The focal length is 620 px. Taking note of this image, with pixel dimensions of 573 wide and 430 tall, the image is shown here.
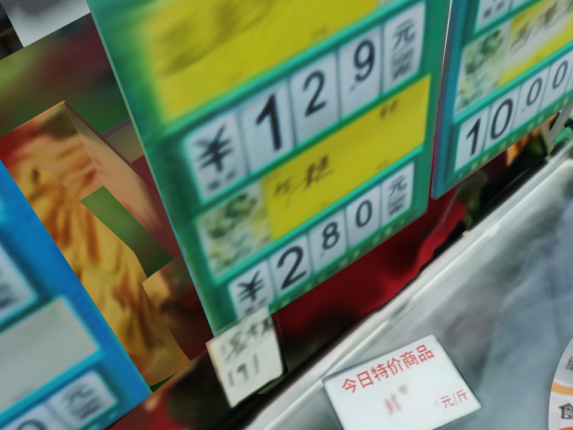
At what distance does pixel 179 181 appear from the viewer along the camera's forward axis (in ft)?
1.135

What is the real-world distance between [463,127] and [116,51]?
32.6 centimetres

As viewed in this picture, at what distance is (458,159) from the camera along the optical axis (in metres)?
0.539

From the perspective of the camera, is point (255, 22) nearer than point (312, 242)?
Yes

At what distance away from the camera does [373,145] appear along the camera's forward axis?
17.59 inches

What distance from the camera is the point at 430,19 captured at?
1.319ft

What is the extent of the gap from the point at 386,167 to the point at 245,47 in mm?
191

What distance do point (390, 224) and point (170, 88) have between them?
279 mm

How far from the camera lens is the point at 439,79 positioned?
1.480 ft

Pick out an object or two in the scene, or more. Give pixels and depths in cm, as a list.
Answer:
- hanging white price tag [238,347]: 48.0 cm
- white price card [415,387]: 65.5 cm

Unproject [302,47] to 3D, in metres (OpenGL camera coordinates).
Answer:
(0.009, 0.093, -0.344)

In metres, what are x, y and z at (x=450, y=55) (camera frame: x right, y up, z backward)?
(0.115, 0.112, -0.442)

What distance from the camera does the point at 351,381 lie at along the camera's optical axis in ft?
2.176

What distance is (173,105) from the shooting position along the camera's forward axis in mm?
311

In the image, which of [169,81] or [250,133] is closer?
[169,81]

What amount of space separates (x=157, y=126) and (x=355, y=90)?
0.143 metres

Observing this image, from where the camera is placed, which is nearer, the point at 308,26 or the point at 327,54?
the point at 308,26

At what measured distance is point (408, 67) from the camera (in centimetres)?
41.8
